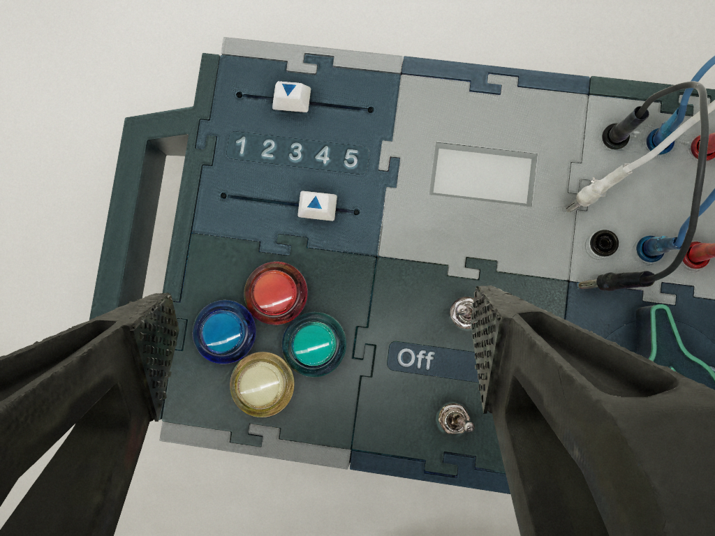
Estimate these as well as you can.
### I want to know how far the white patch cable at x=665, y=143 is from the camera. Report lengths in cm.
25.5 centimeters

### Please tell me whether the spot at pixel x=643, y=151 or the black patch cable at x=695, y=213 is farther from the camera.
The spot at pixel x=643, y=151

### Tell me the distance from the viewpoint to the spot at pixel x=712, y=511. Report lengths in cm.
7.3 centimeters

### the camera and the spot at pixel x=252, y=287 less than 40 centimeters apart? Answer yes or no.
Yes

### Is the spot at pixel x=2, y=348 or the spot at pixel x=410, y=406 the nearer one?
The spot at pixel x=410, y=406

